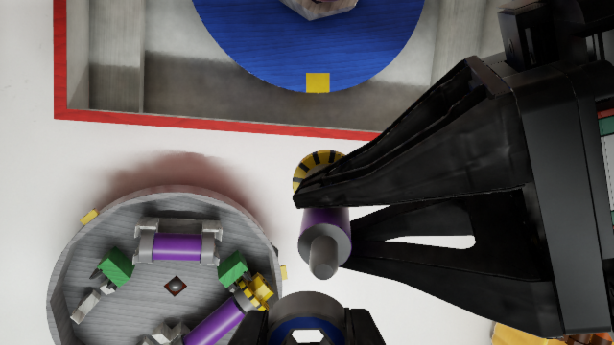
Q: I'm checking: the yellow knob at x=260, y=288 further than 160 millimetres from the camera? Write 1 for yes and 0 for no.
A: 1
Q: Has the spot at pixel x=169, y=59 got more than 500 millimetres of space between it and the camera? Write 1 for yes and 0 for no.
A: 0
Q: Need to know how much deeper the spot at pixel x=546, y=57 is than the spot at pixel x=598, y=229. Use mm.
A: 35
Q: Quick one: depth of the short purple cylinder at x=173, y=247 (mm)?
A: 254
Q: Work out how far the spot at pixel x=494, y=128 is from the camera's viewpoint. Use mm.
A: 88
